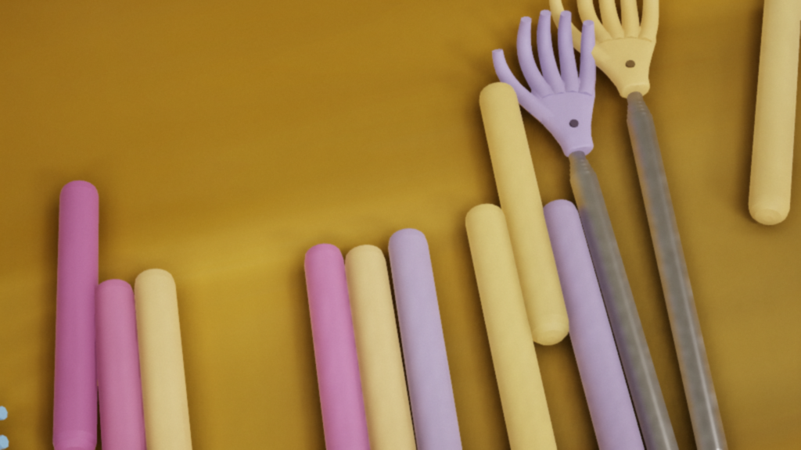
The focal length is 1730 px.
Input: How far into the scene is the pink handle located at (78, 232), counting from the camera?
Output: About 21.8 in
Input: How much distance lies between the pink handle located at (78, 232) and the yellow handle located at (530, 218), point to point?
Output: About 5.7 in
Input: For a two-finger grasp, how wide is the yellow handle located at (530, 218)?
Output: About 0.5 in
Input: Please report the distance between the lens and the hand-shaped utensil located at (622, 44).
Output: About 23.9 in
